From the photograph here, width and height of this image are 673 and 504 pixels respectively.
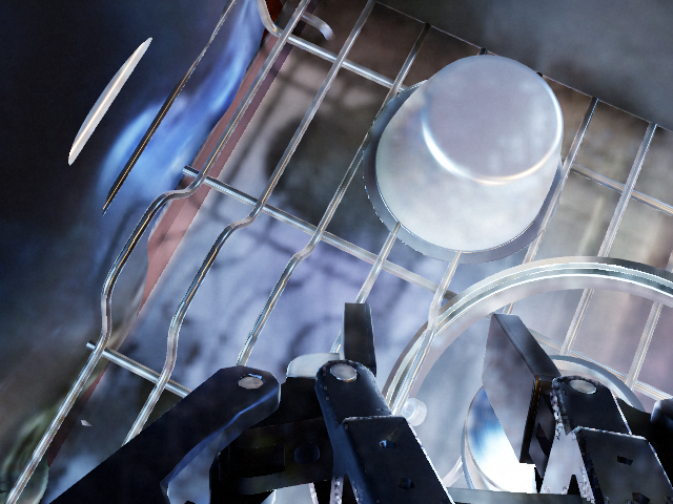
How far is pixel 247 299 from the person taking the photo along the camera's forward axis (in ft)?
1.03

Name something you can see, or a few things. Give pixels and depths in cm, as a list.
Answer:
- small metal bowl [495, 121]: 24.2 cm

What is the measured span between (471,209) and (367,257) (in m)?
0.06

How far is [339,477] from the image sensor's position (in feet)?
0.33

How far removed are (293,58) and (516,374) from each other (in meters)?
0.26

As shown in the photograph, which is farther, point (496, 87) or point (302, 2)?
point (302, 2)

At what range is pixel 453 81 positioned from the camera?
0.804ft

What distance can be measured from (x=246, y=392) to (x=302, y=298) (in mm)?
202

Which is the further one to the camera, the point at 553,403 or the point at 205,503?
the point at 553,403

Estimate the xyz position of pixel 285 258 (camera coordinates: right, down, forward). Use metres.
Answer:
(-0.026, 0.004, 0.321)

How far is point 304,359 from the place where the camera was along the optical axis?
139 millimetres

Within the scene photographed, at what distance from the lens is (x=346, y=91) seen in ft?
1.14

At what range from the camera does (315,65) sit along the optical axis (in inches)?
13.76

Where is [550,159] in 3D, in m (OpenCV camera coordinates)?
(0.083, -0.036, 0.239)

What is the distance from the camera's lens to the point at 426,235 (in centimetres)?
27.8

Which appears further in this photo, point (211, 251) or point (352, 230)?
point (352, 230)

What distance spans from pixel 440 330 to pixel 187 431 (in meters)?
0.18

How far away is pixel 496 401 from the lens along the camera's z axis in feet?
0.52
